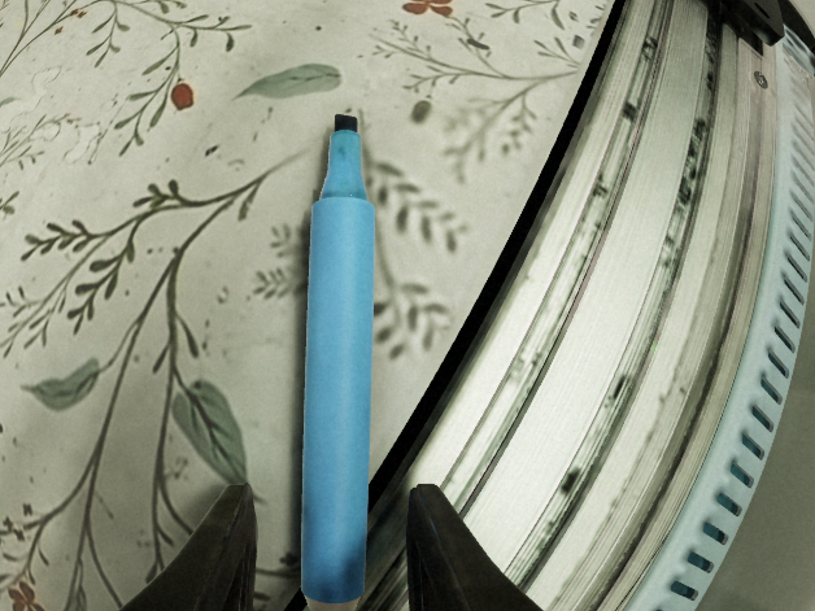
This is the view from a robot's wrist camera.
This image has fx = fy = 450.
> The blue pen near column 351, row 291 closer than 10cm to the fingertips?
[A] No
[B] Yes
B
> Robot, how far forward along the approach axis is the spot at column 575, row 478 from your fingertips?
1.0cm
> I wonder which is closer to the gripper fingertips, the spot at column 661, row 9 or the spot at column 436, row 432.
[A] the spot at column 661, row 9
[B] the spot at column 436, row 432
B
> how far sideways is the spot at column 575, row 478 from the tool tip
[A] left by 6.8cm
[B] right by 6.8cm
B
